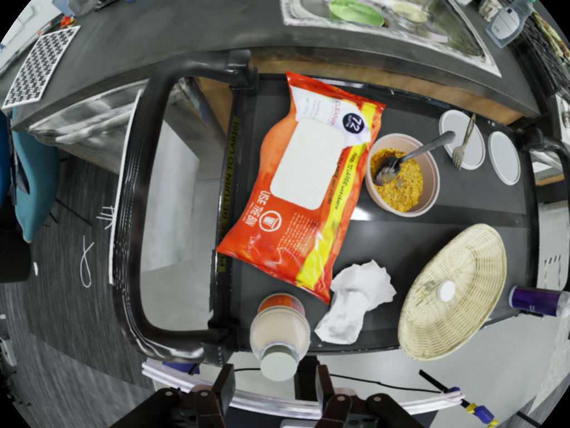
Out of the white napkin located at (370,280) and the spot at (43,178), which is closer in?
The white napkin located at (370,280) is closest.

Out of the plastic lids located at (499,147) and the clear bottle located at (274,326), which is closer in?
The clear bottle is closest.

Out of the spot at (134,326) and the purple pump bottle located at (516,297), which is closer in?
The spot at (134,326) is closest.

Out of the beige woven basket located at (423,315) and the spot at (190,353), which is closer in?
The spot at (190,353) is closest.

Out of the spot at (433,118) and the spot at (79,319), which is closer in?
The spot at (433,118) is closest.

